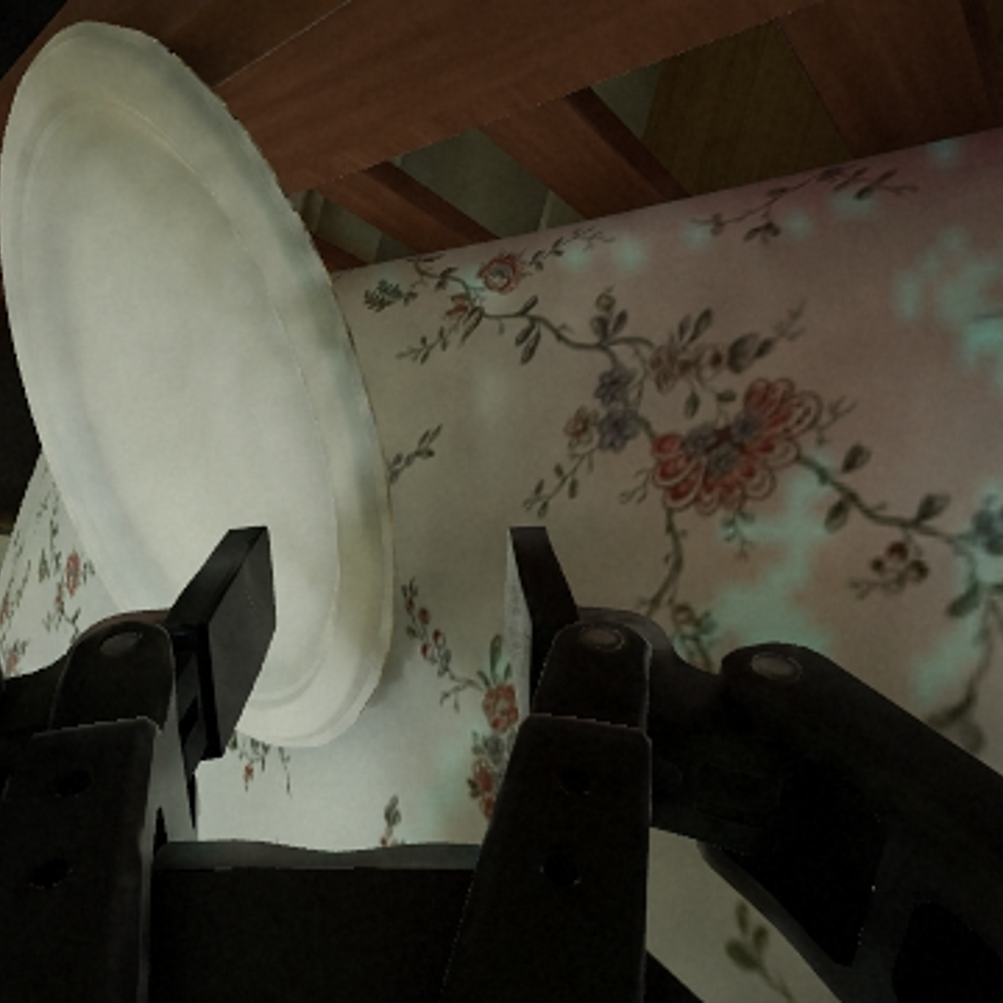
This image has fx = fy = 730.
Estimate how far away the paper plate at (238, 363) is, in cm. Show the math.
True size ≈ 22.9 cm
Edges: (75, 25), (315, 746)
Size in pixels = √((315 − 75)² + (746 − 25)²) = 760 px
Depth = focal length × true size / size in pixels = 730 × 22.9 / 760 = 22.0 cm
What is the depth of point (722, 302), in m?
0.201
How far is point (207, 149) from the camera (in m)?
0.178
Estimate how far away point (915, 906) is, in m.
0.063
